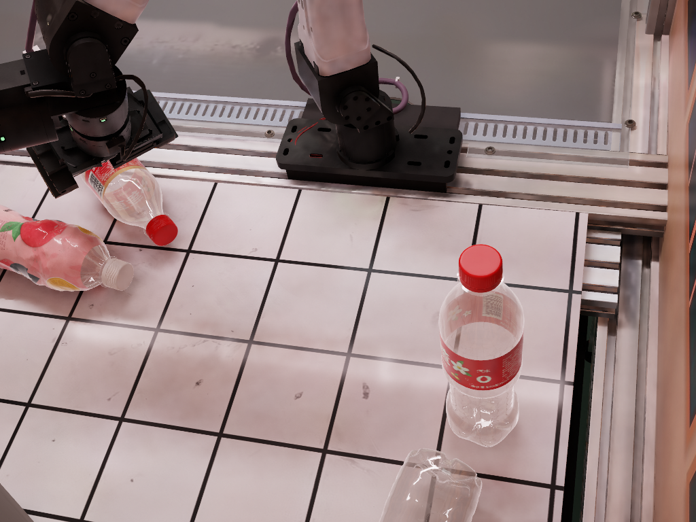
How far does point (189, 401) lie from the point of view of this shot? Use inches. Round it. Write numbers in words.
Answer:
thirty-three inches
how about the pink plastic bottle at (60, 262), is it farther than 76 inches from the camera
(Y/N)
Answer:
N
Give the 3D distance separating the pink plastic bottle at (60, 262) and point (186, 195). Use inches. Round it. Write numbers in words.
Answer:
seven inches
